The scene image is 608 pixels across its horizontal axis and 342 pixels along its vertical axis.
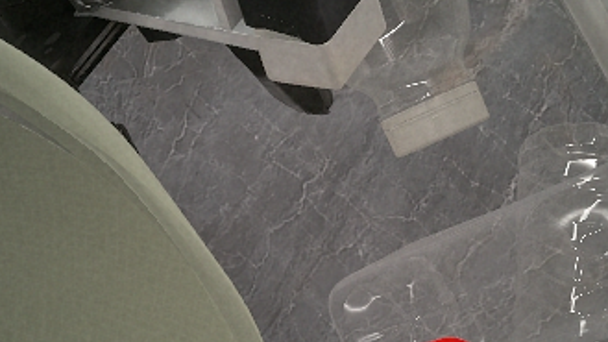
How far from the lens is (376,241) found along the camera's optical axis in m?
1.104

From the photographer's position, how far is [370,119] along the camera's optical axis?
111.8 centimetres

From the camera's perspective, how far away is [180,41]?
108.1 centimetres

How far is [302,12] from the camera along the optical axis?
0.806 m

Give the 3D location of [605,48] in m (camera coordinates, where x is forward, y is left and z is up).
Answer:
(1.229, -0.134, 0.054)

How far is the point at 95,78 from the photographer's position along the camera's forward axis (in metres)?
1.058

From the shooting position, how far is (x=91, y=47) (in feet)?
2.811

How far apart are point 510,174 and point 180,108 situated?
0.155 m

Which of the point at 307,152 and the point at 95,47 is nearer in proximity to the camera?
the point at 95,47

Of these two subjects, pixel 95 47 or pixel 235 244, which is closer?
pixel 95 47

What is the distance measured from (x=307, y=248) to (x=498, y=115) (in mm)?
115

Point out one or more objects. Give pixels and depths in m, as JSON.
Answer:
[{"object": "clear plastic bottle", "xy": [468, 287], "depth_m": 1.001}]

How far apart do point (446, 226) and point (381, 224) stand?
31 mm

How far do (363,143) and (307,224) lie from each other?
4.6 centimetres

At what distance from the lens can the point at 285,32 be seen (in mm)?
820

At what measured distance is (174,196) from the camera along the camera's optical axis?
1062mm

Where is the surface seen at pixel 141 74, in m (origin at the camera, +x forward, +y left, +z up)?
(1.069, 0.063, 0.037)
